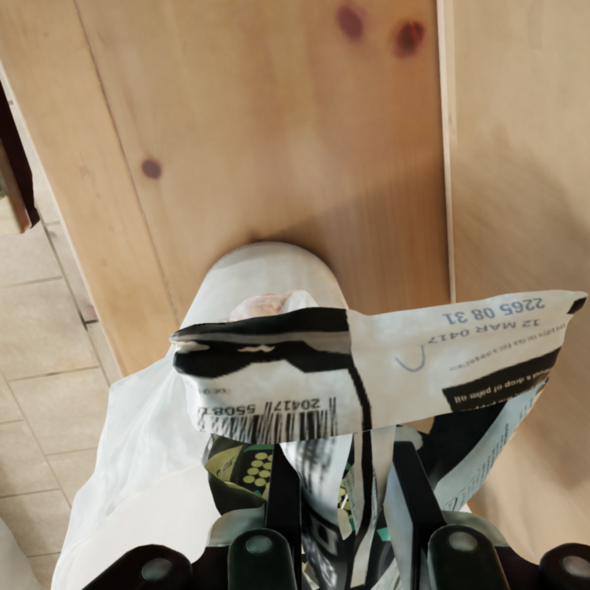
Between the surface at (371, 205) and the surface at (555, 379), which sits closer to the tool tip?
surface at (555, 379)
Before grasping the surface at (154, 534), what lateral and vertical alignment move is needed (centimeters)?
left: 11.1, down: 17.6
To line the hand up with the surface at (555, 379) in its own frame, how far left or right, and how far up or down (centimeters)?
right: 17.1, down: 7.1
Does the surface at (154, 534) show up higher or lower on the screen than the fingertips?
lower
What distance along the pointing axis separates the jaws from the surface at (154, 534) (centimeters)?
19.9
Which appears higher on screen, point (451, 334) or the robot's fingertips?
point (451, 334)
